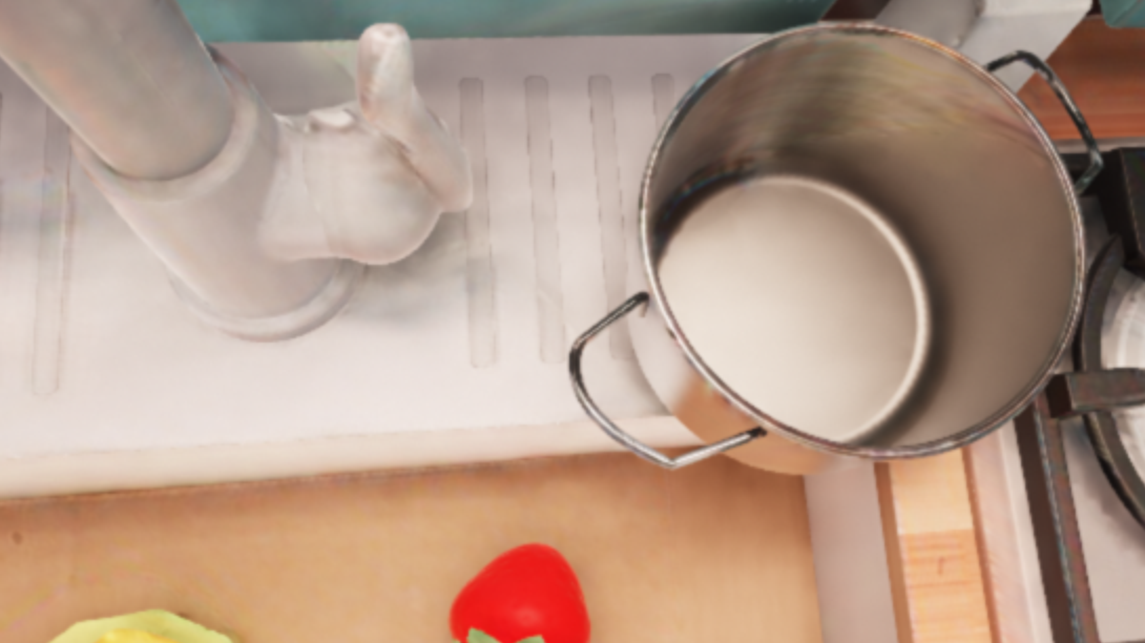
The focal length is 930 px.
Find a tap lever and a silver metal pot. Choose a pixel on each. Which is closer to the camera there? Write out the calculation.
Tap lever: pixel (368, 185), depth ≈ 19.4 cm
Silver metal pot: pixel (812, 198), depth ≈ 25.9 cm
Compare the depths: 19.4 < 25.9
Closer: tap lever
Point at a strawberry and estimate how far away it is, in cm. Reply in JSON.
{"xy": [492, 612], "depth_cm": 27.5}
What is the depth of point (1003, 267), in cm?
22.2
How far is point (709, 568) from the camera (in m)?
0.318
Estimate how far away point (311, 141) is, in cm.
19.5
